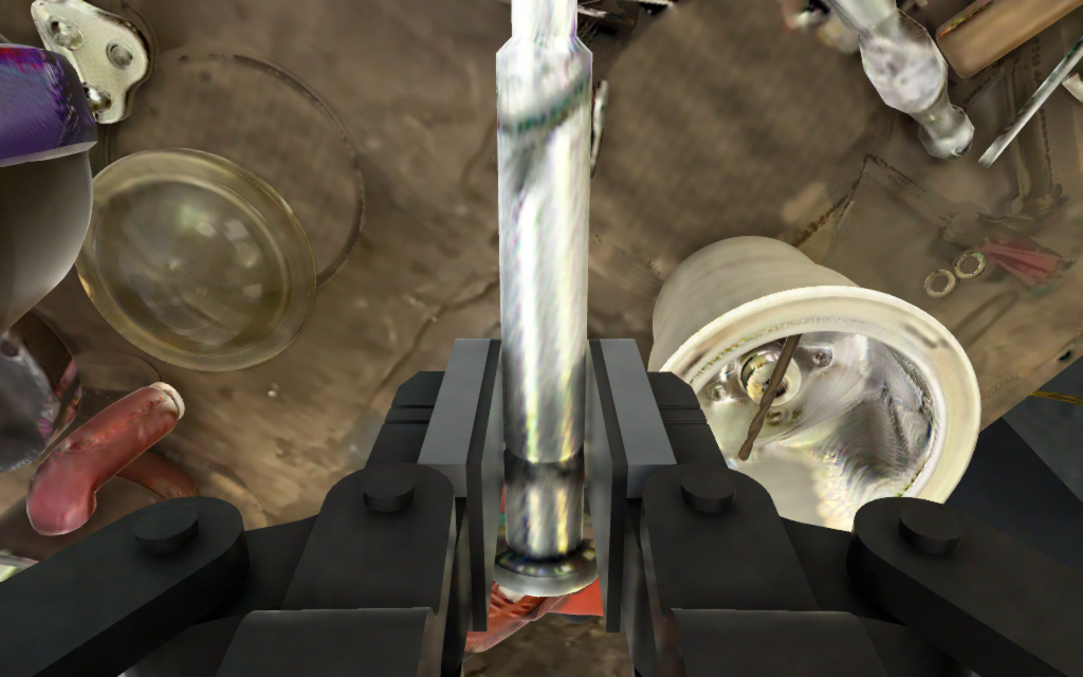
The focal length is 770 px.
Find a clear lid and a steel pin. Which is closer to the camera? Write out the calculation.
Clear lid: at (163, 282), depth ≈ 34.1 cm
Steel pin: at (540, 56), depth ≈ 9.1 cm
Depths: 9.1 < 34.1
Closer to the camera: steel pin
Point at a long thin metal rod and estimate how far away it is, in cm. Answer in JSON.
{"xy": [1004, 139], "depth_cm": 30.0}
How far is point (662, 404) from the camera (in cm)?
10.0
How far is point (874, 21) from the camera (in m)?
0.298
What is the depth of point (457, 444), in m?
0.083
